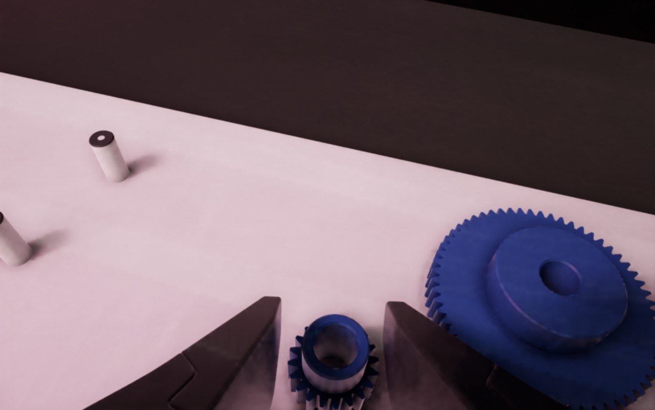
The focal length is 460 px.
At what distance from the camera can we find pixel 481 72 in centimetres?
22.0

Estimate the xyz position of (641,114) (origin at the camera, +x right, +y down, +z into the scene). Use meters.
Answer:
(0.141, -0.041, 0.206)

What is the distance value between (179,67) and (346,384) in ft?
0.55

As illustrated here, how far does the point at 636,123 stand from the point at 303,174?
151mm

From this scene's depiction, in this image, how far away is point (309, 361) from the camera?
102mm

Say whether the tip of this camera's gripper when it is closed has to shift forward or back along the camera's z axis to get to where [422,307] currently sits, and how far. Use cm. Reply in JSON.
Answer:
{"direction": "forward", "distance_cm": 2.7}

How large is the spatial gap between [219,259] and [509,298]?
0.08 m

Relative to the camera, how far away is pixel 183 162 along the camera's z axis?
0.17m

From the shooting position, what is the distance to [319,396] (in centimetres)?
10.8

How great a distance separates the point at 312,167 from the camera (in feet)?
0.55

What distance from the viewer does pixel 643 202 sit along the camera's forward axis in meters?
0.17

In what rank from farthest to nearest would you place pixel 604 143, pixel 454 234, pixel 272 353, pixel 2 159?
1. pixel 604 143
2. pixel 2 159
3. pixel 454 234
4. pixel 272 353

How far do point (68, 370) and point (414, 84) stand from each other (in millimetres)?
173

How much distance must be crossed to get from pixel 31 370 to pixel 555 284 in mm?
143

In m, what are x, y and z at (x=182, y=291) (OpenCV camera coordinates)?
(-0.043, 0.025, 0.135)

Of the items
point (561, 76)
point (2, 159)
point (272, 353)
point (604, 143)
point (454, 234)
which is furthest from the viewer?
point (561, 76)

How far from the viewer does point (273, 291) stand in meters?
0.14

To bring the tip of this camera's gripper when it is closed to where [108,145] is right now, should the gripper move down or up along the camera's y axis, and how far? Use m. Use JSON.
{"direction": "up", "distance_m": 0.046}

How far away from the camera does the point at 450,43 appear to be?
235mm

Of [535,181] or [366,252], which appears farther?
[535,181]

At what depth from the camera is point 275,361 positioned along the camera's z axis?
9.5 centimetres

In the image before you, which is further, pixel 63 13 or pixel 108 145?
pixel 63 13

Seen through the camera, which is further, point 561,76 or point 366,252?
point 561,76

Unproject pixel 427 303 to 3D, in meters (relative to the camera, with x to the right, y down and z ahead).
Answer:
(0.029, 0.029, 0.133)

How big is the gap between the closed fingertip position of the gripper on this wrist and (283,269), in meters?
0.04

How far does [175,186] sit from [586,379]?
0.14 meters

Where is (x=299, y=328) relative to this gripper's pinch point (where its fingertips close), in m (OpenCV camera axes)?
(-0.009, 0.008, 0.022)
